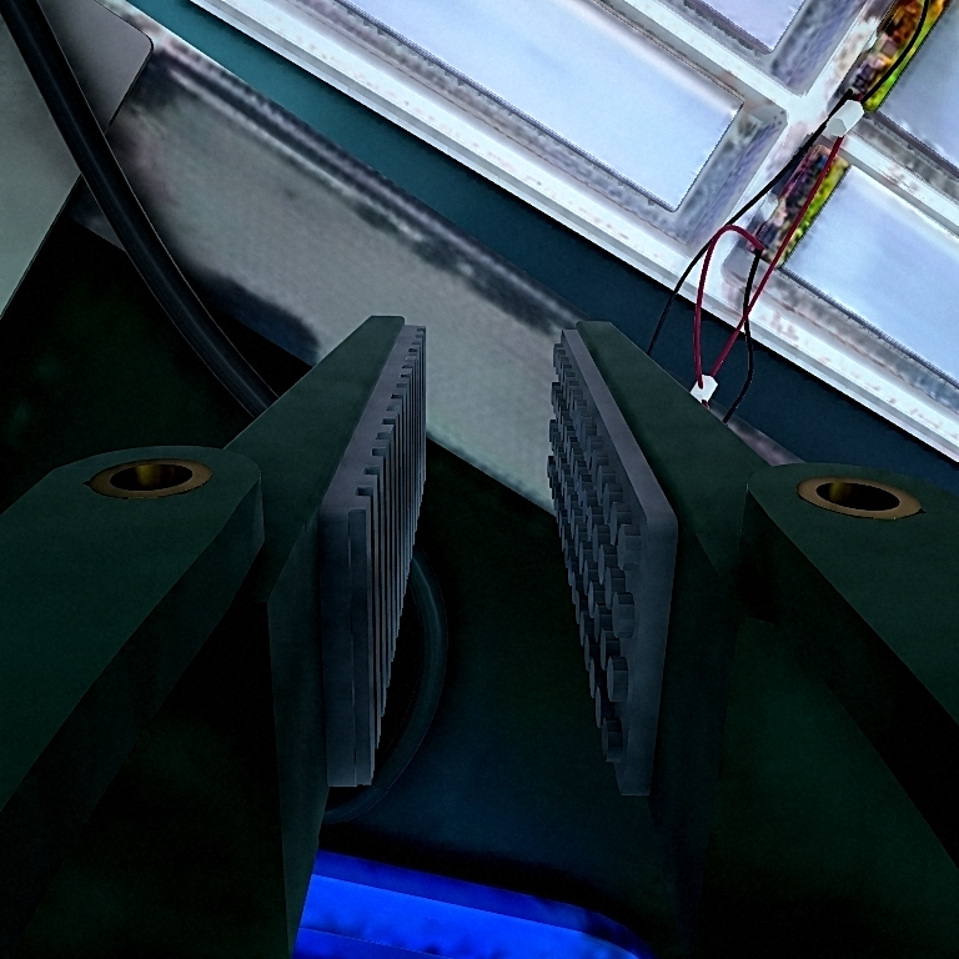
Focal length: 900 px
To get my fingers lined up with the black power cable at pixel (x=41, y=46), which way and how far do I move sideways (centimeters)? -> left: 8.2 cm
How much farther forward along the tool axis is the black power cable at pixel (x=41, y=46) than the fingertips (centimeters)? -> 6.5 cm
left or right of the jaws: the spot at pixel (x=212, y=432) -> left
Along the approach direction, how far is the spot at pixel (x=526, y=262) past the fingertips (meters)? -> 0.081 m
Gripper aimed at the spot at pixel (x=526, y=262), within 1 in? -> yep
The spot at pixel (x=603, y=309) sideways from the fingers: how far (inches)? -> right: 1.0 in
